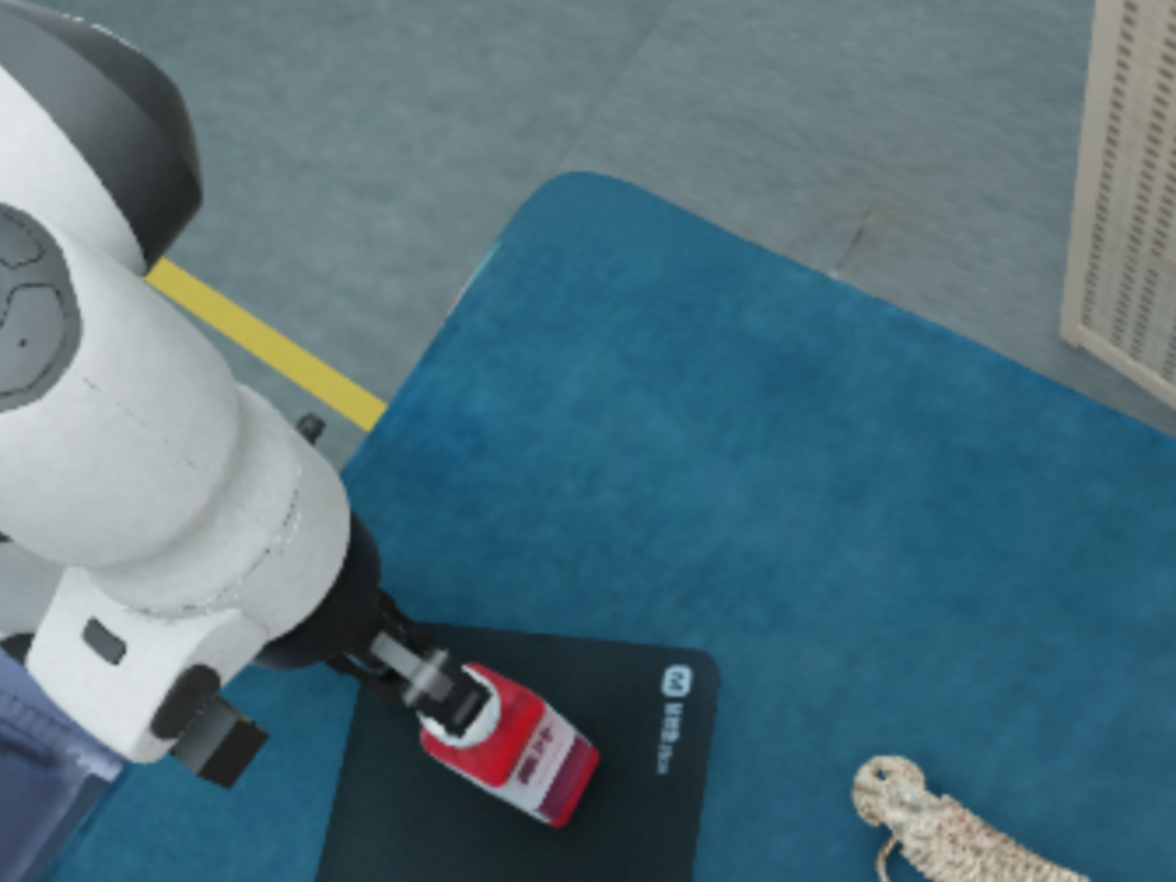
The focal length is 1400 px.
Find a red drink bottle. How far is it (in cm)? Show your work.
Location: (505, 761)
Opposite edges: (486, 787), (542, 697)
Apparent span = sqrt((542 - 486)**2 + (787 - 697)**2) = 106 px
Physical span ~ 5.7 cm
Distance = focal length * physical span / apparent span = 1400 * 5.7 / 106 = 75.3 cm
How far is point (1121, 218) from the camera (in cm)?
138.6
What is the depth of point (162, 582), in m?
0.460
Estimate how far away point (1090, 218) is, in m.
1.428
